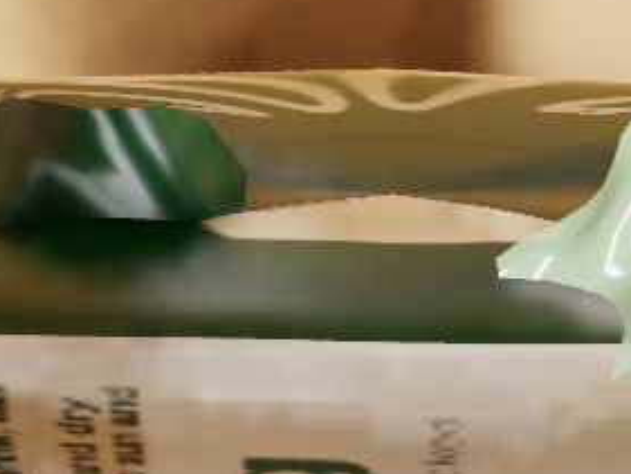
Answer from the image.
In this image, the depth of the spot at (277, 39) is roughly 12cm.
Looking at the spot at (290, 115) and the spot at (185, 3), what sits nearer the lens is the spot at (290, 115).
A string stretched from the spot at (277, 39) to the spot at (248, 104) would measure 5cm.
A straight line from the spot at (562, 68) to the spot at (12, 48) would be 5cm long.
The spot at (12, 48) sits 12cm from the camera.
